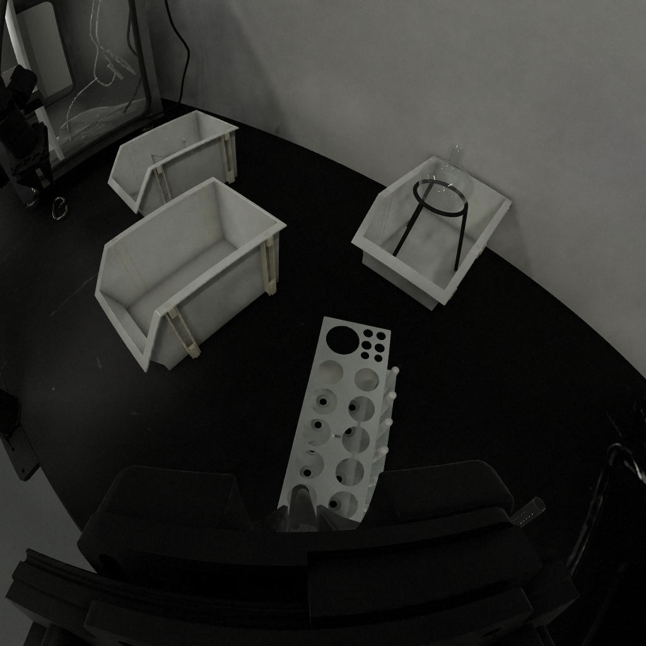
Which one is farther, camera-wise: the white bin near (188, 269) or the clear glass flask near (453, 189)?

Farther: the white bin

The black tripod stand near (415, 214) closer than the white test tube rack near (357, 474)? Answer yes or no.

no

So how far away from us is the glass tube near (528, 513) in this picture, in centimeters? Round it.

Approximately 20 cm.

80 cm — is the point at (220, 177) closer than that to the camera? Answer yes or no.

yes

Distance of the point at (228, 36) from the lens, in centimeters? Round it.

I'd estimate 53 cm.

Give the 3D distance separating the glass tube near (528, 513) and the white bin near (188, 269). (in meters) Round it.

They're about 0.50 m apart.

